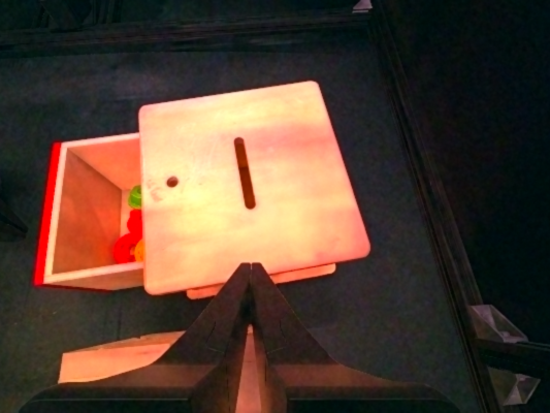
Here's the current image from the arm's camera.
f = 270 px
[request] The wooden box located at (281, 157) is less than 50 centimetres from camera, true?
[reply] yes
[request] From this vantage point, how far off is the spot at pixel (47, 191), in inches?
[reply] Maybe 7.7 inches.
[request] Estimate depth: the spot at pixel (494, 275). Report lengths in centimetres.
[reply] Maybe 25.4 centimetres.
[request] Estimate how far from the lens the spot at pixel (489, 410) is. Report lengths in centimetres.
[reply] About 24.6 centimetres from the camera.
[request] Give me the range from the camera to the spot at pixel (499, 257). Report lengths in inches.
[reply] Close to 9.7 inches.
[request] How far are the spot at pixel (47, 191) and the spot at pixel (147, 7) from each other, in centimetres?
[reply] Roughly 36.5 centimetres in a straight line.
